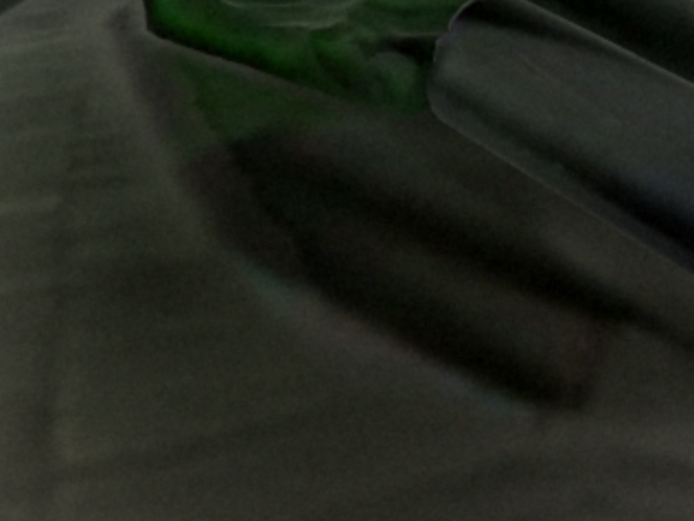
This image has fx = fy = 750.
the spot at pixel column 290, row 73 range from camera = 15.9 centimeters
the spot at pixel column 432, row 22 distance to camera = 15.7 centimeters
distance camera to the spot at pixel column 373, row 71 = 14.4 centimeters
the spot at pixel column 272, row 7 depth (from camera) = 16.7 centimeters
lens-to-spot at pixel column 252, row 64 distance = 16.4 centimeters
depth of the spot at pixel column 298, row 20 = 16.0 centimeters
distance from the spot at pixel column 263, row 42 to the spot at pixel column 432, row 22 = 3.8 centimeters
